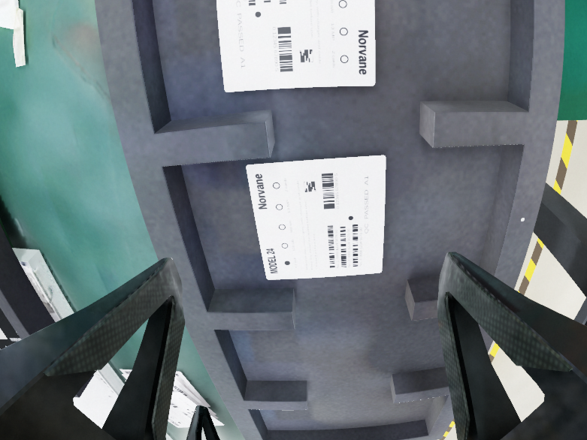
> What's the depth of the dark grey foam tray at pixel (352, 339) in this frame? Use m. Round it. Number only.
0.25
> Going by depth from the camera, is the spot at pixel (557, 70) the nearer one relative to the white label card at pixel (299, 220)?
Yes
> How far is the spot at pixel (332, 22) located from the white label card at pixel (299, 220)? Use m. Round it. Number only.
0.10
> In this picture, how far from the camera is the spot at pixel (543, 87)? Use m. Round it. Number only.
0.12
> Please tell me the depth of the spot at pixel (301, 315) as seen from the camera. Use m. Round it. Number only.
0.24
> Can you estimate how far the spot at pixel (543, 87) is from the dark grey foam tray at pixel (352, 339)? Use m. Round it. Number only.
0.21
> Distance of the spot at pixel (304, 5) from the lens? Use m. Round it. Number only.
0.13
> Report the depth difference of the spot at pixel (508, 186) with respect to the spot at pixel (332, 22). Use m. Round it. Number only.
0.03
